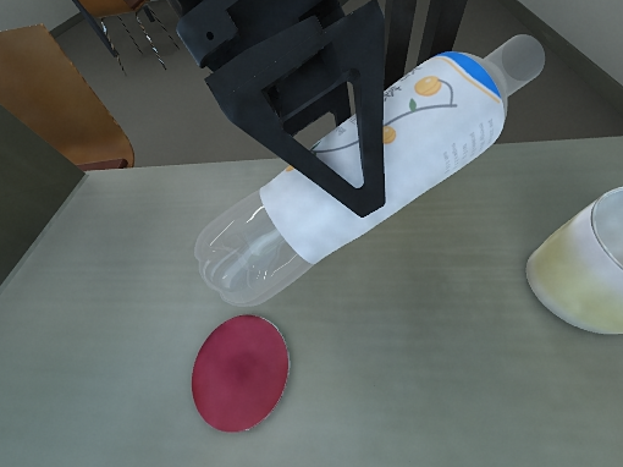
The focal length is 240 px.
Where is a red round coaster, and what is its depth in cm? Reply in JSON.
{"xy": [237, 366], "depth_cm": 21.4}
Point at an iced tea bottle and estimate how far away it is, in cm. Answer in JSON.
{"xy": [434, 106], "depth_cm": 11.0}
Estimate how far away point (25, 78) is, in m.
0.741
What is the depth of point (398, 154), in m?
0.114
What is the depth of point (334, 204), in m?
0.120
